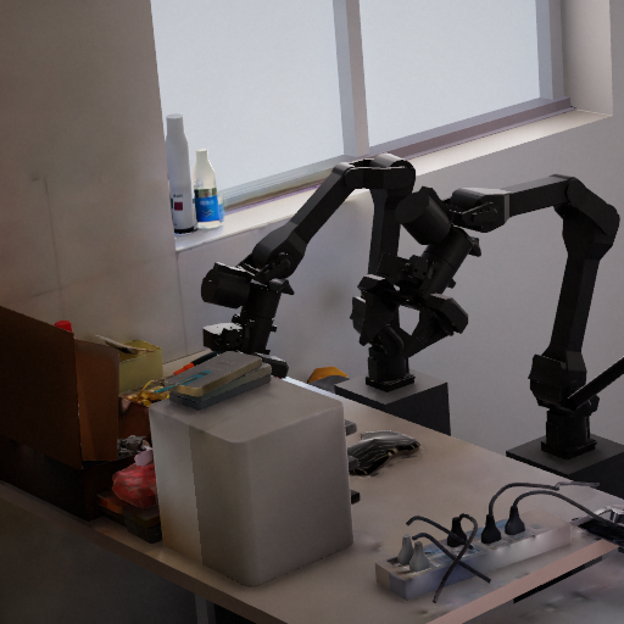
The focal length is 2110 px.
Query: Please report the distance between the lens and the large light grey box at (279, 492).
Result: That's 292 centimeters.
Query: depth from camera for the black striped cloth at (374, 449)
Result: 333 centimeters, roughly.
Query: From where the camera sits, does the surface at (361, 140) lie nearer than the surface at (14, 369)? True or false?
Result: false
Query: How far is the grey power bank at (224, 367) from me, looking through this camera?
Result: That's 303 centimeters.
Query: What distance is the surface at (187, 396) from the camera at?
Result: Its depth is about 299 centimeters.
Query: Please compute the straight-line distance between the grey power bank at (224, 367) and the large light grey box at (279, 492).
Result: They're about 22 centimeters apart.
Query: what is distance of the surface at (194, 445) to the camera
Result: The surface at (194, 445) sits about 294 centimeters away.
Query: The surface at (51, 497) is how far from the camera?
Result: Maybe 326 centimeters.
